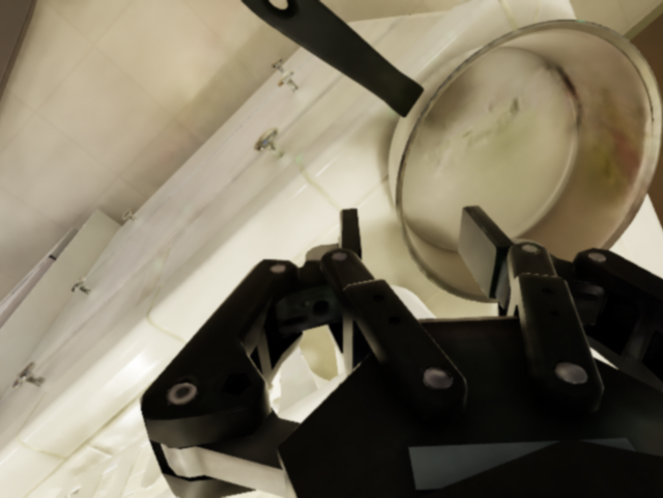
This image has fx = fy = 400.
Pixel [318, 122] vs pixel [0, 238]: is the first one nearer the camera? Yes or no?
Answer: yes
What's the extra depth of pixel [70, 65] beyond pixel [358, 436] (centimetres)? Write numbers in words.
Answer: ninety-two centimetres
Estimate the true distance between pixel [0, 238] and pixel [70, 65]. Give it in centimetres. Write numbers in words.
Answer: fifty-three centimetres
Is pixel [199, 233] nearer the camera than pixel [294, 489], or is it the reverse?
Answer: pixel [294, 489]
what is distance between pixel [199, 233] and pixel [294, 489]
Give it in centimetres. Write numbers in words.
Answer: thirty-seven centimetres
